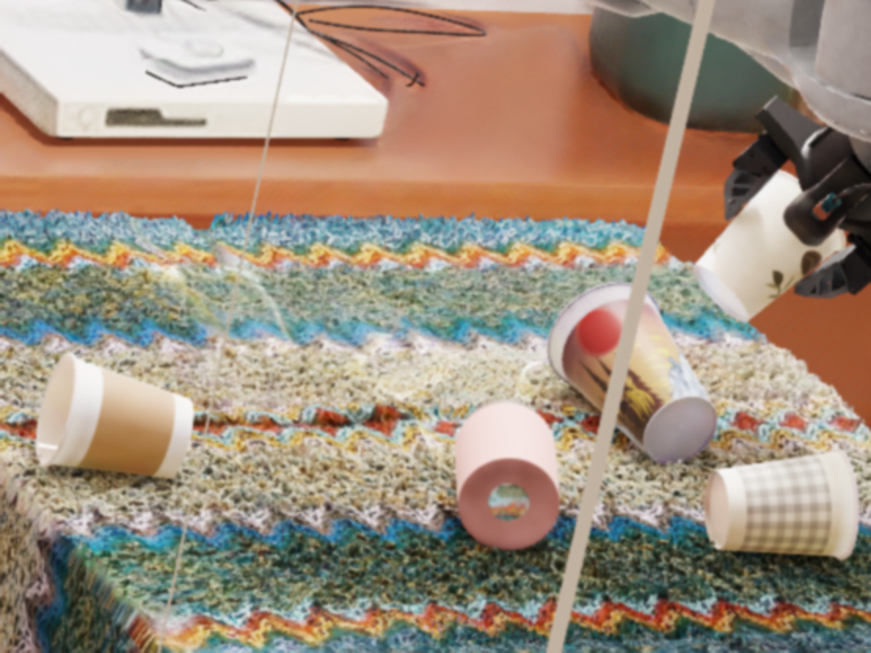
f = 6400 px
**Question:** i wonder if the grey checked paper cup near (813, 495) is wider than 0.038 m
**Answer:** yes

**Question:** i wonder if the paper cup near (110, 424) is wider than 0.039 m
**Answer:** yes

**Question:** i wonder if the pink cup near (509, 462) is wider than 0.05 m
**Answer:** yes

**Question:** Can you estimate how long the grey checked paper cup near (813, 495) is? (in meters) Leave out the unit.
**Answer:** 0.11

